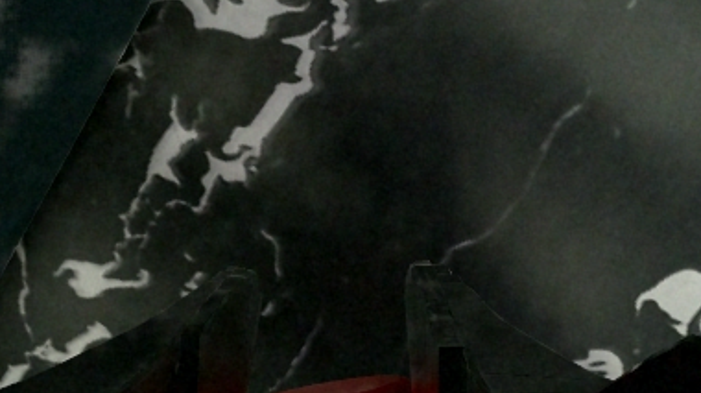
**What's the depth of the surface at (281, 257) in this frame in cm? Leave out the unit.**
18.9

**Need to know if the surface at (406, 37) is further from the camera than the surface at (67, 4).**
yes

**Compare the depth of the surface at (240, 347) and the surface at (436, 115). Which is farther?**
surface at (436, 115)

**camera distance: the surface at (415, 314) less than the surface at (497, 157)?**
yes

**Determine the distance from the surface at (240, 347) to the surface at (436, 115). I need it in cm. Leave out the unit.**
8.3

